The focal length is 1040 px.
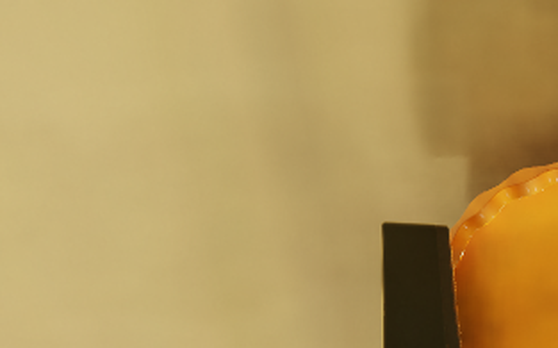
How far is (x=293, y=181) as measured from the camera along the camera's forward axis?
135 mm

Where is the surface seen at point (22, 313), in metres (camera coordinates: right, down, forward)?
(-0.035, 0.019, 0.146)

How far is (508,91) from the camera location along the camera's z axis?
12.8cm

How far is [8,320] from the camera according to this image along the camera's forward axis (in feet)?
0.481

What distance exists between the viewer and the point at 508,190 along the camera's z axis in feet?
0.345

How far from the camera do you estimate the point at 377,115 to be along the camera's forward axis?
0.430 feet

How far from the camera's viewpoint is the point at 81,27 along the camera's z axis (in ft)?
0.428

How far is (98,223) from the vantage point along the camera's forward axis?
0.459 feet

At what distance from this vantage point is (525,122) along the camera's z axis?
5.11 inches

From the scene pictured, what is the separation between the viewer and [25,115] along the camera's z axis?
135 mm
